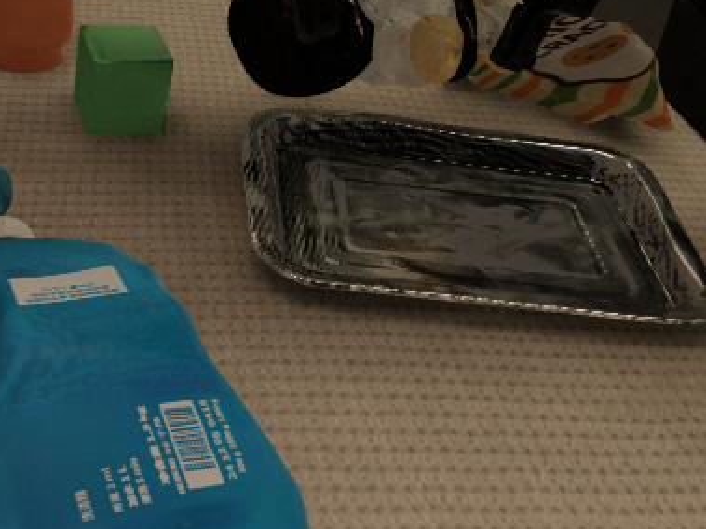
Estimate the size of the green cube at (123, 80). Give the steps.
Real size ≈ 6.8 cm
Opposite edges: (123, 26), (123, 134)
Size in the image = 134 − 26 = 108 px
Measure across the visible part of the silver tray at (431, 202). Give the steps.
Real size ≈ 25.8 cm
Opposite edges: (245, 189), (687, 236)
Size in the image = √((687 − 245)² + (236 − 189)²) = 444 px
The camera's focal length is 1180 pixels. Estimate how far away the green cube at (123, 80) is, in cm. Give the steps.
Distance = focal length × real size ÷ size in the image = 1180 × 6.8 ÷ 108 = 74.3 cm
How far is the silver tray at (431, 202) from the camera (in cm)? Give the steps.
Distance = focal length × real size ÷ size in the image = 1180 × 25.8 ÷ 444 = 68.6 cm
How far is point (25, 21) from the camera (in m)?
0.754
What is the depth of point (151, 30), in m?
0.741
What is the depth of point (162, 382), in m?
0.429
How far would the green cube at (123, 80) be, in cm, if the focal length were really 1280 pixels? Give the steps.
Distance = focal length × real size ÷ size in the image = 1280 × 6.8 ÷ 108 = 80.6 cm
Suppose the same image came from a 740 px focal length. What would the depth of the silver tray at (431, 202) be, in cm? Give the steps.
Distance = focal length × real size ÷ size in the image = 740 × 25.8 ÷ 444 = 43.0 cm
